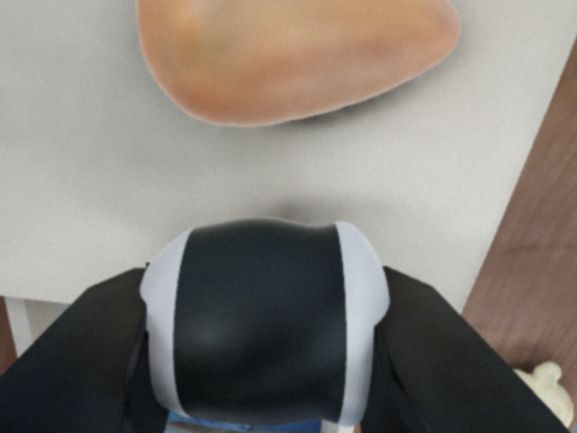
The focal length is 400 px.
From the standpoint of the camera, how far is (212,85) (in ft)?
0.17

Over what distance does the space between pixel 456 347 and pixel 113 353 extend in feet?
0.14

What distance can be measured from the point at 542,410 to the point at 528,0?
72 mm

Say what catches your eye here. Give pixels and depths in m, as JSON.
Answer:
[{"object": "orange carrot", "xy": [221, 23], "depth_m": 0.046}]

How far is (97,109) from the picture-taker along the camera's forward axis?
8.4 cm

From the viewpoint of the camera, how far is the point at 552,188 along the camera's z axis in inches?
7.97

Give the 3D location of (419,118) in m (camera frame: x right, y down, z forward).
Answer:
(0.028, -0.021, 0.085)

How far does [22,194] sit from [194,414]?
0.07m

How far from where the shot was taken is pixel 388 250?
99 millimetres

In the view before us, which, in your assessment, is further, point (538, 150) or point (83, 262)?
point (538, 150)

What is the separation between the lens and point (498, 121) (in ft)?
0.28

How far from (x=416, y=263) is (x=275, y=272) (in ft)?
0.18

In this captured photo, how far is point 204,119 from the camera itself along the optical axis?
61mm

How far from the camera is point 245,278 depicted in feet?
0.18

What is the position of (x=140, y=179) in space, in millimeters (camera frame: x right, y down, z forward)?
(-33, -8, 90)

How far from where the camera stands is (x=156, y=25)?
0.05 m

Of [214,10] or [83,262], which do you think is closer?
[214,10]

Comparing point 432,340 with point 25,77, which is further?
point 25,77
